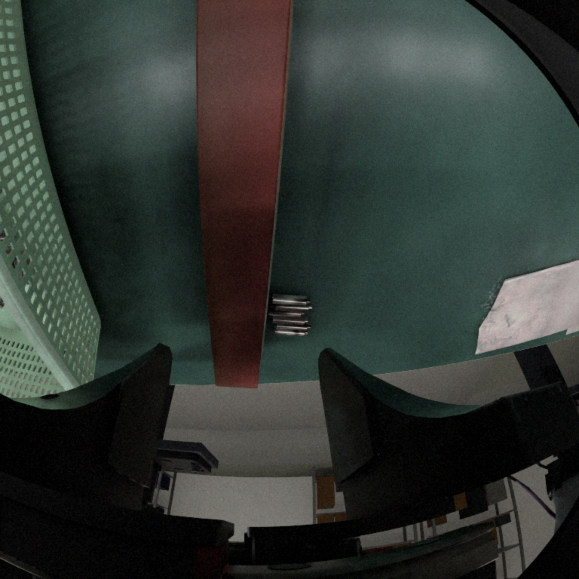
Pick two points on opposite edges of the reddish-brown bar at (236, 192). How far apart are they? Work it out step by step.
Actual size ~ 2.6 cm
Edges: (199, 191), (278, 194)
Size in pixels = sqrt((278 - 199)**2 + (194 - 191)**2) = 79 px
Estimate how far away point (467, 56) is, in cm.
7.8
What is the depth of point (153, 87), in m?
0.101
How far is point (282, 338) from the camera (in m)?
0.201
